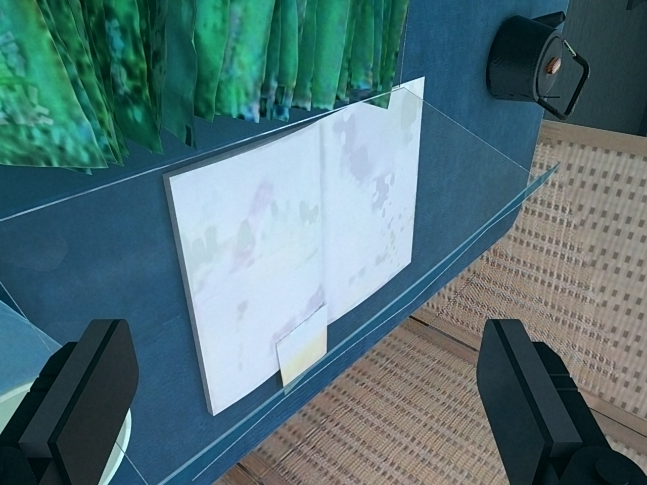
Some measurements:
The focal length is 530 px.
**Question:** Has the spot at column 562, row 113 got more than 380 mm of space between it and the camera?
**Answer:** Yes

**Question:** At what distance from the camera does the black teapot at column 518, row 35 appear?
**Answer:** 583 mm

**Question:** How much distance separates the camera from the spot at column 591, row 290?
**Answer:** 933 mm

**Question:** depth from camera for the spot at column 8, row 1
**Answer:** 156 mm

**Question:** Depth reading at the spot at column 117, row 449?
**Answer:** 229 mm

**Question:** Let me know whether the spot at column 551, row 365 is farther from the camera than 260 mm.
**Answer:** No

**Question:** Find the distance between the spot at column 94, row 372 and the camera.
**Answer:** 108 mm

